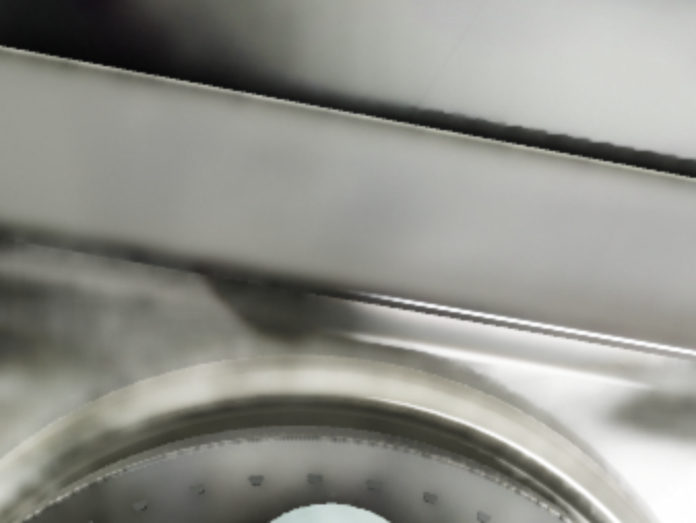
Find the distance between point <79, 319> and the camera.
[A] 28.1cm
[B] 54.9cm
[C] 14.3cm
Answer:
C
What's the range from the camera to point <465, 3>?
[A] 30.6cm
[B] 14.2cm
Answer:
B
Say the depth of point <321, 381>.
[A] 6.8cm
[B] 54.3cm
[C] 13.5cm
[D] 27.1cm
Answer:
C
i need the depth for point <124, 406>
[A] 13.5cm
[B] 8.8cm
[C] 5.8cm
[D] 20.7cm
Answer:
A
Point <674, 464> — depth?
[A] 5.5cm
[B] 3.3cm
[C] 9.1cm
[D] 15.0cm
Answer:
D
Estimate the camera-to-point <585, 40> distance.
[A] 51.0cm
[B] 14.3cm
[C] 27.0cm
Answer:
B
